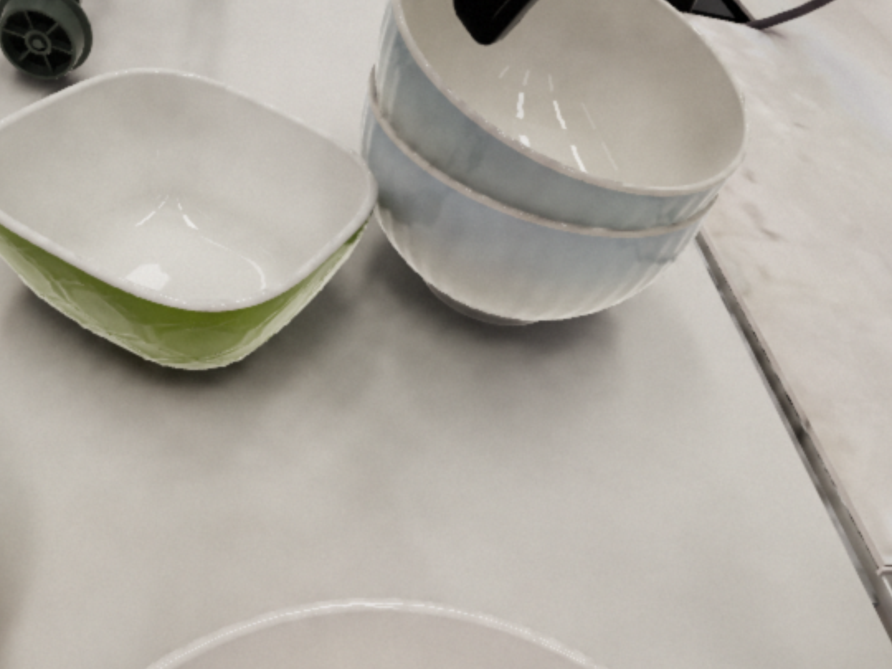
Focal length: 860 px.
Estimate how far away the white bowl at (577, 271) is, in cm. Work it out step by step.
Actual size: about 9.4 cm
Opposite edges: (370, 171), (656, 279)
Apparent size = sqrt((656 - 370)^2 + (279 - 171)^2) = 306 px
Depth = focal length * actual size / apparent size = 860 * 9.4 / 306 = 26.4 cm
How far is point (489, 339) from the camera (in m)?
0.299
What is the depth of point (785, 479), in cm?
28.5
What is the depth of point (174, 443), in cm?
23.9
